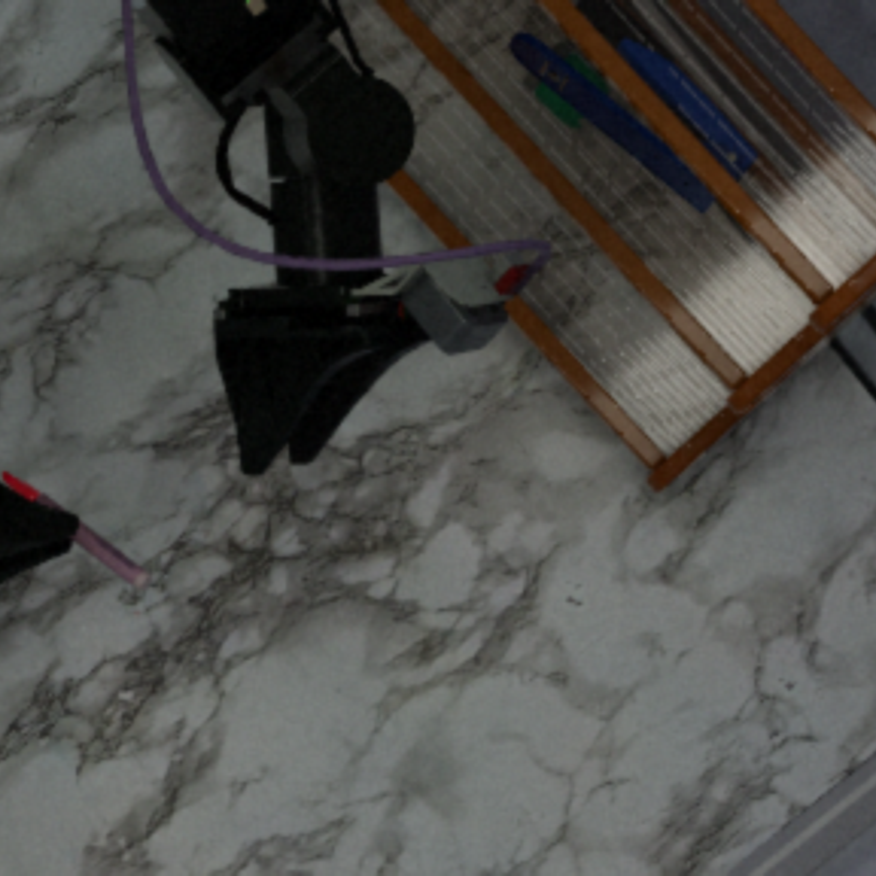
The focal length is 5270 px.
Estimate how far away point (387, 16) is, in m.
2.98
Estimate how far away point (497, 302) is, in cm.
271.8
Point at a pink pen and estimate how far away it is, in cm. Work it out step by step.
Position in the image: (114, 555)
Edge pixels: (76, 529), (148, 586)
Size in the image = √((148 - 76)² + (586 - 529)²) = 92 px
Physical size ≈ 5.1 cm
Distance from the camera = focal length × physical size / size in the image = 5270 × 5.1 / 92 = 292.1 cm
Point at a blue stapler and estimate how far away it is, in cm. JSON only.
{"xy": [542, 62], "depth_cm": 295.0}
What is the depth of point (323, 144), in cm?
266.9
